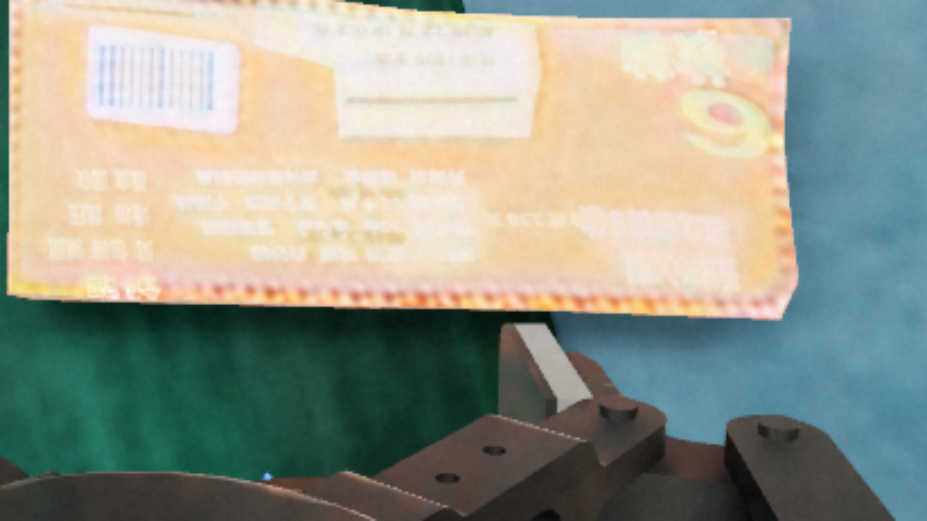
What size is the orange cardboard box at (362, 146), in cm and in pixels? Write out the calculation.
Real size ≈ 21.9 cm
Edge pixels: (9, 137), (784, 158)
Size in the image = sqrt((784 - 9)^2 + (158 - 137)^2) = 775 px
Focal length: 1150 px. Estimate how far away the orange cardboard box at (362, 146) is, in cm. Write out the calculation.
Distance = focal length * real size / size in the image = 1150 * 21.9 / 775 = 32.5 cm
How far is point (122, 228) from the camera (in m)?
0.322
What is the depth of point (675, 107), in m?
0.325
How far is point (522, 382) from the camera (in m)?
0.172
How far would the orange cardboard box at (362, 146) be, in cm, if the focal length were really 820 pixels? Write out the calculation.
Distance = focal length * real size / size in the image = 820 * 21.9 / 775 = 23.2 cm
